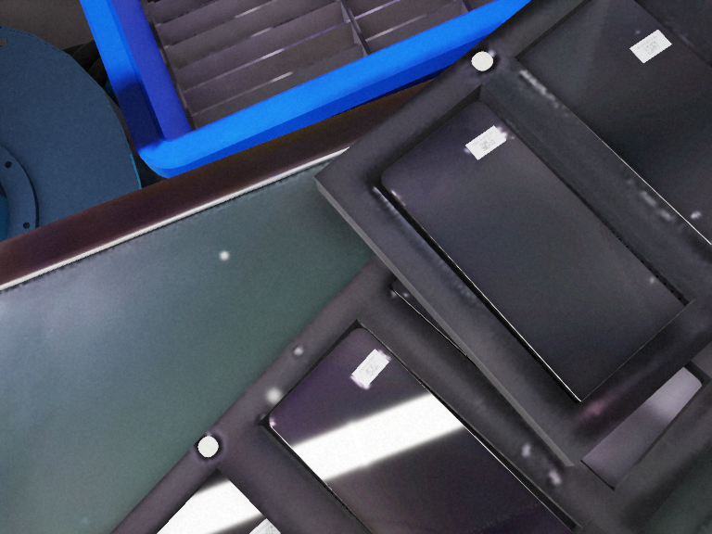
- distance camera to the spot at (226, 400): 47.2 centimetres
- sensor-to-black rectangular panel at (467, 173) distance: 44.9 centimetres
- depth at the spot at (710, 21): 45.3 centimetres
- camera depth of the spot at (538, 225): 43.8 centimetres
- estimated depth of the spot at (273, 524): 43.0 centimetres
